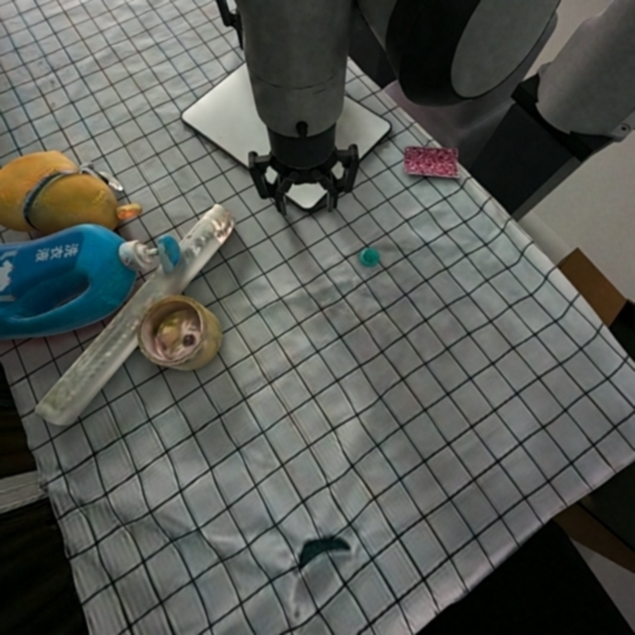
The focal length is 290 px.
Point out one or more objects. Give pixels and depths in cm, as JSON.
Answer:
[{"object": "yellow tape roll", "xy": [213, 338], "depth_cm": 37.4}, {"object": "playing card", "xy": [417, 155], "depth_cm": 48.0}, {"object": "blue detergent bottle", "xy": [40, 286], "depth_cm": 35.6}]

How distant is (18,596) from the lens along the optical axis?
1.095 ft

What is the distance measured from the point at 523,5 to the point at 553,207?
1.381 meters

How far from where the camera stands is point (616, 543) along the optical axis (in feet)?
1.985

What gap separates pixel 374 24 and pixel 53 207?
423 mm

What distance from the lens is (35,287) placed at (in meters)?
0.355

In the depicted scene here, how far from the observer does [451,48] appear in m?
0.165

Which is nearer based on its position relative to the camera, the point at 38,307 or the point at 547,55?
the point at 38,307

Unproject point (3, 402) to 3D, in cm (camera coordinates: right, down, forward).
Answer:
(-50.5, 13.6, 46.8)

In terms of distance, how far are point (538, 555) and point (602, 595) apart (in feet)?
0.358

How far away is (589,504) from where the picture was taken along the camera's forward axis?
636 mm

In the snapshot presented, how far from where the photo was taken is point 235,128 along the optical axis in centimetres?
49.3

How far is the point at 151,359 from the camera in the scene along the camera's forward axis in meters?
0.345

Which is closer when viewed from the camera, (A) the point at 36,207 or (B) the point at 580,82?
(A) the point at 36,207

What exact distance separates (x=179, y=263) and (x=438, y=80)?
34.1 cm

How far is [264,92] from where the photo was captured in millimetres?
247

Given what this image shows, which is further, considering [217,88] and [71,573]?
[217,88]

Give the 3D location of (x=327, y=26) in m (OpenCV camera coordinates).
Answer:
(0.007, -0.205, 0.205)
